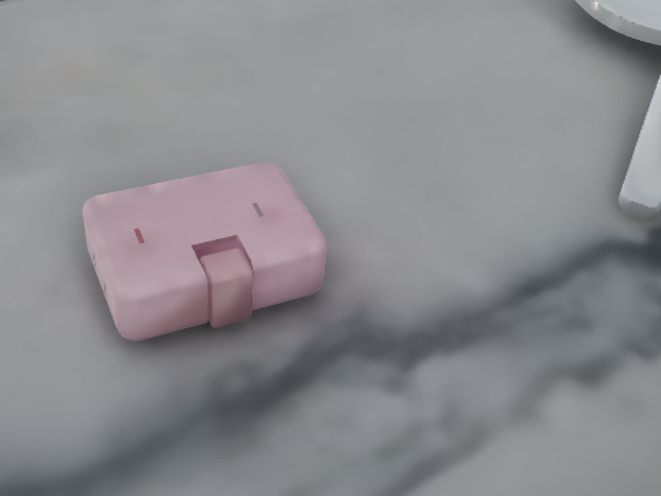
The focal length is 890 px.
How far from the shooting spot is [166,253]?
0.857ft

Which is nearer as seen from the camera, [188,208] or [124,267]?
[124,267]

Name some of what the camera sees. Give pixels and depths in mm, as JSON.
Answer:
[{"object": "pink rounded block", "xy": [219, 226], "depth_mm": 272}]

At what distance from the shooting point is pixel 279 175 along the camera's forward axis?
11.49 inches

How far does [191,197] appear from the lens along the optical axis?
0.919ft

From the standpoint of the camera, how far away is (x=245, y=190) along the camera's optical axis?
285 millimetres

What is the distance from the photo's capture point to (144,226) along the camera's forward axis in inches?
10.59

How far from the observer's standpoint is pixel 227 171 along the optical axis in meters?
0.291

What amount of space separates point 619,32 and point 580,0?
24 mm

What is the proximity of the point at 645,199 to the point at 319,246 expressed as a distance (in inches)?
5.18

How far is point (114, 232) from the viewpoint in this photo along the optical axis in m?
0.266

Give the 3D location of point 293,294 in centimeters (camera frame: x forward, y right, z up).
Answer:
(27.6, -1.1, -1.4)

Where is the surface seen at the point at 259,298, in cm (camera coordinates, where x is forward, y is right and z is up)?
(27.1, -2.1, -1.5)

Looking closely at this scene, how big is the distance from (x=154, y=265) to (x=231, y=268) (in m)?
0.022

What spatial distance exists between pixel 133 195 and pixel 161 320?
0.043m

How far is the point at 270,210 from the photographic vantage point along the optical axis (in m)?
0.279
